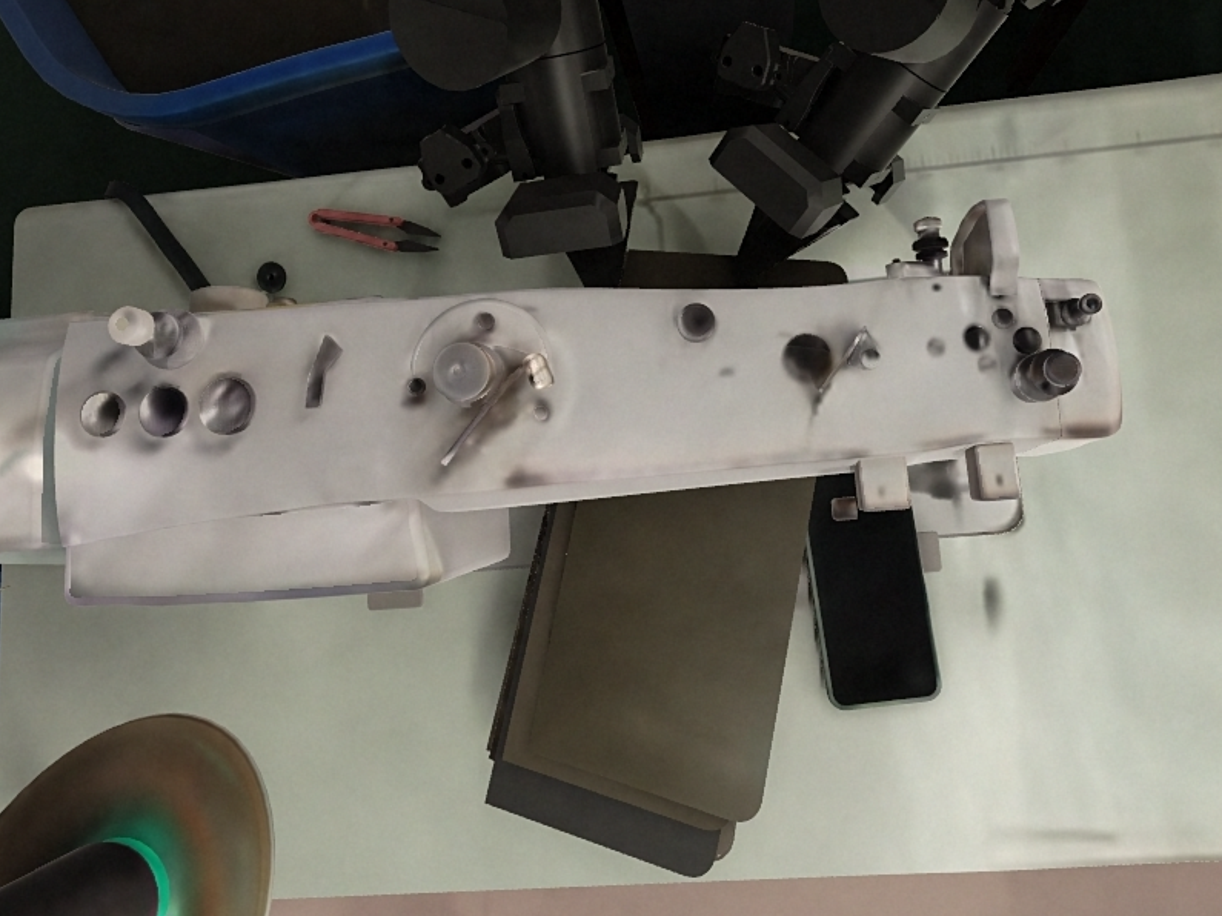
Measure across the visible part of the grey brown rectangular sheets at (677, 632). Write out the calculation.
Real size ~ 13.9 cm
Edges: (555, 612), (786, 651)
Apparent size = sqrt((786 - 555)**2 + (651 - 612)**2) = 234 px
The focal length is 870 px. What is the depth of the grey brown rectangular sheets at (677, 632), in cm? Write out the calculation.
Distance = focal length * real size / apparent size = 870 * 13.9 / 234 = 51.7 cm
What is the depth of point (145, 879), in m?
0.339
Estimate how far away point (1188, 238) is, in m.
0.604
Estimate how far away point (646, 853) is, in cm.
50.4
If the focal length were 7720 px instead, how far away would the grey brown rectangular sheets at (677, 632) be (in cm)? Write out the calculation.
Distance = focal length * real size / apparent size = 7720 * 13.9 / 234 = 458.6 cm
